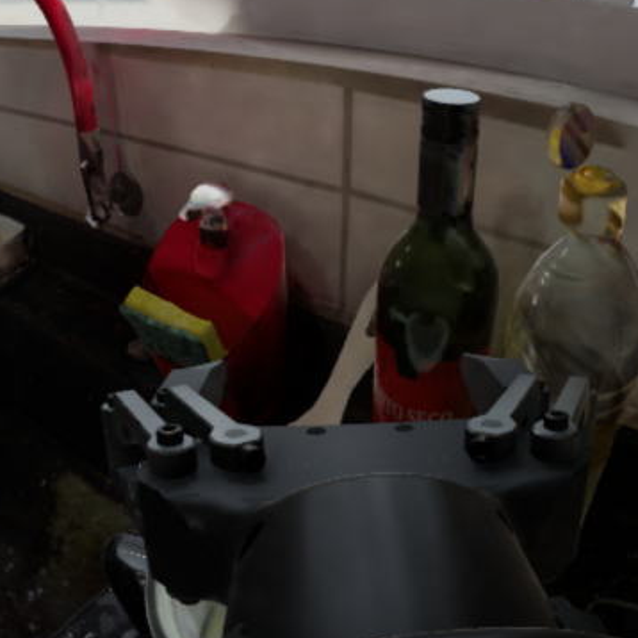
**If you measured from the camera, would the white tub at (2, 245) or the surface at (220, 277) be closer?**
surface at (220, 277)

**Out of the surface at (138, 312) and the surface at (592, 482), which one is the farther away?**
surface at (138, 312)

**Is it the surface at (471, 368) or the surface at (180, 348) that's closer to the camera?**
surface at (471, 368)

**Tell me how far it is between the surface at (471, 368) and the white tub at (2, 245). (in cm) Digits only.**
65.1

